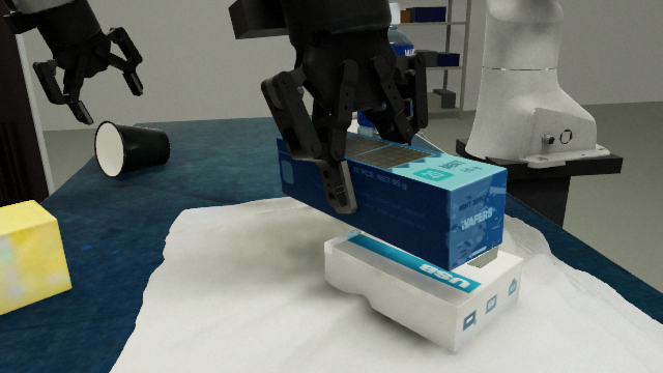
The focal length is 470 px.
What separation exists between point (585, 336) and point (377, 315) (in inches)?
6.04

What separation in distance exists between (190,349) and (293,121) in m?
0.183

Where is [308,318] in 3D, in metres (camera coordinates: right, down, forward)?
(-0.018, 0.103, 0.364)

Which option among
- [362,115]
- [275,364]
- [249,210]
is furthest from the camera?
[249,210]

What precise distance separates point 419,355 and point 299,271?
14.9cm

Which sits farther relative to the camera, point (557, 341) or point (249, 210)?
point (249, 210)

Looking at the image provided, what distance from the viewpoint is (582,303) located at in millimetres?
385

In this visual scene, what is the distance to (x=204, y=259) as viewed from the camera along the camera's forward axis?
0.461 m

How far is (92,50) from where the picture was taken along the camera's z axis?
671mm

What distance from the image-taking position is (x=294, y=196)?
1.305 ft

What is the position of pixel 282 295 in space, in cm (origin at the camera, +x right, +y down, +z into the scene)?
(-4.1, 9.2, 39.3)

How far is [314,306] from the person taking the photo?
1.255 ft

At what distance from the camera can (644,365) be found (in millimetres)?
310

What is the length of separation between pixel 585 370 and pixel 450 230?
0.149 meters

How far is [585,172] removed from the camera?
722 millimetres

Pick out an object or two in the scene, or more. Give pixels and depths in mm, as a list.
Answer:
- blue cookie box [461, 198]: 263 mm
- black cup [138, 153]: 734 mm

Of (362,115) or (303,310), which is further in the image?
(362,115)

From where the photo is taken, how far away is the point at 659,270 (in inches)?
72.85
